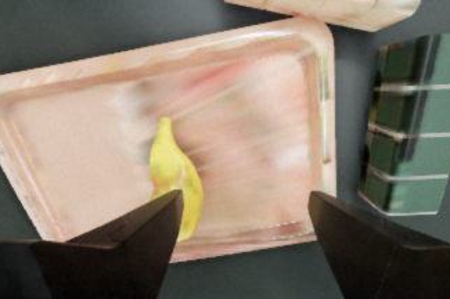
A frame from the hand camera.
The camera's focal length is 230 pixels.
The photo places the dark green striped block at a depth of 11.6 centimetres.
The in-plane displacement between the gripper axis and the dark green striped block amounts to 8.7 centimetres right and 4.4 centimetres up.
